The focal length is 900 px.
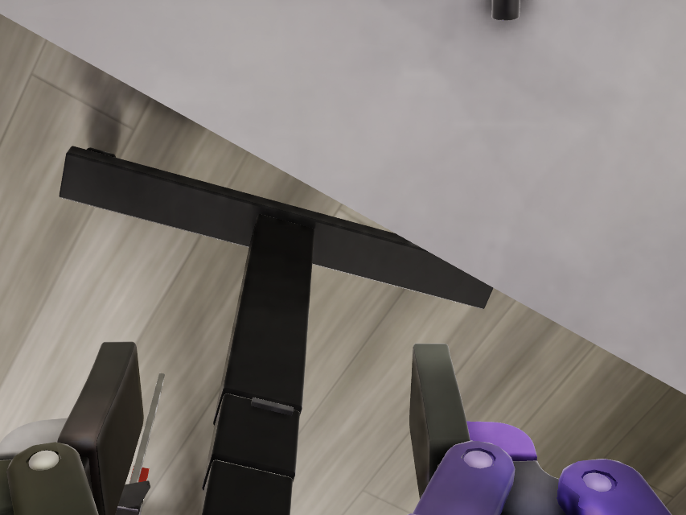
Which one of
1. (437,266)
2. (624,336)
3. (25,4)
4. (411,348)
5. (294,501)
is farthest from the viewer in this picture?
(294,501)

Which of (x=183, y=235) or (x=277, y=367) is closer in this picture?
(x=277, y=367)

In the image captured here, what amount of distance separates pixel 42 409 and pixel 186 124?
55.9cm

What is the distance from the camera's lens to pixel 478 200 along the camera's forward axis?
1.152ft

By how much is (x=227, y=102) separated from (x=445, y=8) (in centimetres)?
8.6

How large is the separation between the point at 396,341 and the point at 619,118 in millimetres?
1077

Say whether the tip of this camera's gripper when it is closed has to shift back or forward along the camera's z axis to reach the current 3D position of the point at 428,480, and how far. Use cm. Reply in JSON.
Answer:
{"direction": "back", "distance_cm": 3.6}

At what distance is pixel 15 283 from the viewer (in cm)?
135.6

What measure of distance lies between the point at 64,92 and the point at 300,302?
46.6 cm

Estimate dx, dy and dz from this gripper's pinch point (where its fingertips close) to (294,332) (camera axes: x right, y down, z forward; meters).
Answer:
(-0.038, 0.056, 0.781)

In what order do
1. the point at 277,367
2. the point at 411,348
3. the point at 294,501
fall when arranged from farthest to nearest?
the point at 294,501
the point at 411,348
the point at 277,367

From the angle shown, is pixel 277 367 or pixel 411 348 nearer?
pixel 277 367

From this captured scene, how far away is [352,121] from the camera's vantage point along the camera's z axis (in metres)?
0.34

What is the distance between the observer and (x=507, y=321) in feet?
4.52

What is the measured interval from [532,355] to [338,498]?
1.389ft

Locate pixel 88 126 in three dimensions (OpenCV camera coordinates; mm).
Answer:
(-351, -180, 1240)

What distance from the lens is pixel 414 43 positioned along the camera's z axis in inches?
12.72

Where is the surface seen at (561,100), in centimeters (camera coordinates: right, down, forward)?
(8.0, -5.7, 33.2)

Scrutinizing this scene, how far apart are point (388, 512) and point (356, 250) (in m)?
0.56

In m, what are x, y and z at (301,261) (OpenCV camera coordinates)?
(-0.051, 0.006, 1.123)

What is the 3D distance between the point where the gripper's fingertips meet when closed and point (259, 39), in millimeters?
163

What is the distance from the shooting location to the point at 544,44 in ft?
1.06

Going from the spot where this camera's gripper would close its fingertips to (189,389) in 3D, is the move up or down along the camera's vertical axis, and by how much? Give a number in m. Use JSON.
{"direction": "down", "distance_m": 0.185}

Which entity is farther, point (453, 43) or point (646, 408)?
point (646, 408)

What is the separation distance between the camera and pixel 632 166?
0.34 metres

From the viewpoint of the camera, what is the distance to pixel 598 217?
0.35 m

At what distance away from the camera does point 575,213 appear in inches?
13.91
